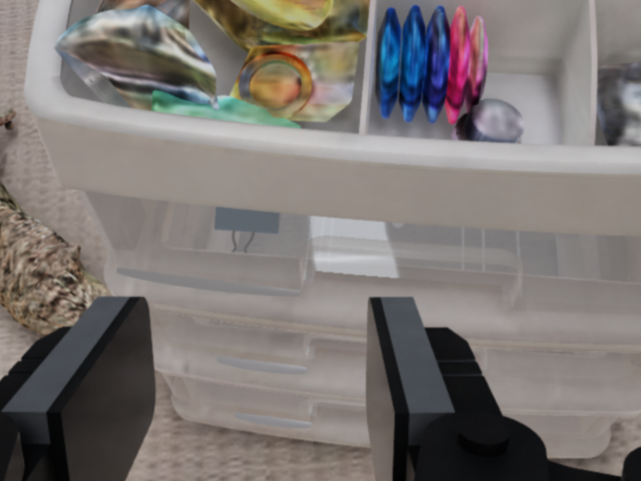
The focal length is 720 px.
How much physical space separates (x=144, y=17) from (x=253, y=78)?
0.03m

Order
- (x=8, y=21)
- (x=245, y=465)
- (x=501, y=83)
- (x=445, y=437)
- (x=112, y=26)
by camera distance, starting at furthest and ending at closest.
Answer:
(x=8, y=21)
(x=245, y=465)
(x=501, y=83)
(x=112, y=26)
(x=445, y=437)

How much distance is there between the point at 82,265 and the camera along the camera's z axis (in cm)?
39.9

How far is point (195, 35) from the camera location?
23.9 centimetres

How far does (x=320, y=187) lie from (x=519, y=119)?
5.9 cm

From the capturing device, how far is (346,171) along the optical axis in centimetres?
18.5

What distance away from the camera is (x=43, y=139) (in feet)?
0.65

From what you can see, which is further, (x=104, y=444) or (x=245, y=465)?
(x=245, y=465)

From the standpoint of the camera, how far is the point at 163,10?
208mm

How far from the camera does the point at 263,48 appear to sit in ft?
0.68

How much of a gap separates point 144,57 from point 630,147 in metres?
0.13

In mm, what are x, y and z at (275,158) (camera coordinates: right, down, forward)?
(-11, -21, 185)

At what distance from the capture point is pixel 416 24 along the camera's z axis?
19.5 centimetres

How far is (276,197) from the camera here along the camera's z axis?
19.9 centimetres

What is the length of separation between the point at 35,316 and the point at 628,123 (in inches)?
11.51

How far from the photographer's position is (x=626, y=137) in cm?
19.9

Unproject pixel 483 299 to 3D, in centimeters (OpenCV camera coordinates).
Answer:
(5.6, 2.0, 24.9)

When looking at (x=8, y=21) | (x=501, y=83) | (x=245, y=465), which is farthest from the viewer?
(x=8, y=21)

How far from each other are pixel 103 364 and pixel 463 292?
176mm

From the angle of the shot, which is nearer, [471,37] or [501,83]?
[471,37]

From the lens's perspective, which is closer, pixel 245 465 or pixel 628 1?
pixel 628 1

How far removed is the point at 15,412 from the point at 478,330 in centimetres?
18.6

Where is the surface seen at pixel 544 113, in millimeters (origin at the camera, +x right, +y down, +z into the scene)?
(67, -38, 216)
